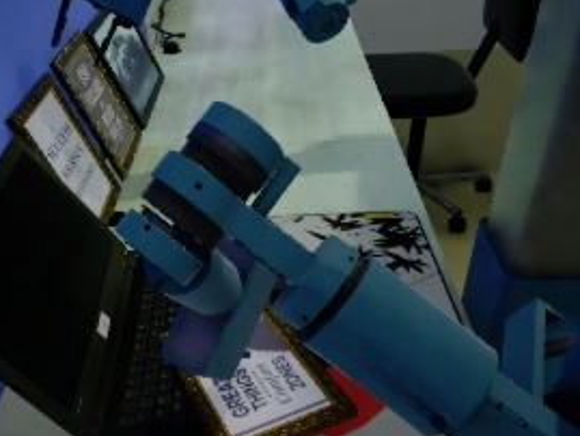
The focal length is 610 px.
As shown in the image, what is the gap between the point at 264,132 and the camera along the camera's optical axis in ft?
1.177

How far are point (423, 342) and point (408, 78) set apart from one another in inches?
79.17

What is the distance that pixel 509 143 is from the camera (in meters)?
0.806

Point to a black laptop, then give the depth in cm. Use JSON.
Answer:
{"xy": [37, 288], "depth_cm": 65.9}

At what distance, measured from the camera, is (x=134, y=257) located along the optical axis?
88.7cm

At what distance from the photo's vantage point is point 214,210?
34.9 centimetres

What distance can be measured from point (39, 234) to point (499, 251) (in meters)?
0.580

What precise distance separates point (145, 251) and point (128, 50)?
1.185m

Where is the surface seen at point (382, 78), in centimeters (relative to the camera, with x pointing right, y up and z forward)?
(31.0, 47.8, 226.4)

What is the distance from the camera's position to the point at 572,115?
2.219ft

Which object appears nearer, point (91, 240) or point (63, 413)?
point (63, 413)

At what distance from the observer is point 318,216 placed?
1.034m

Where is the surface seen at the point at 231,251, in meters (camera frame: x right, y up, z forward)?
(-0.050, -0.028, 0.513)

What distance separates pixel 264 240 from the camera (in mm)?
358

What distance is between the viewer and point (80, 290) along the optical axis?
2.400 ft

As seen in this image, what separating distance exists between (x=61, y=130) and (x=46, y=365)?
484mm

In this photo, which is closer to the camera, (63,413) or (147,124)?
(63,413)
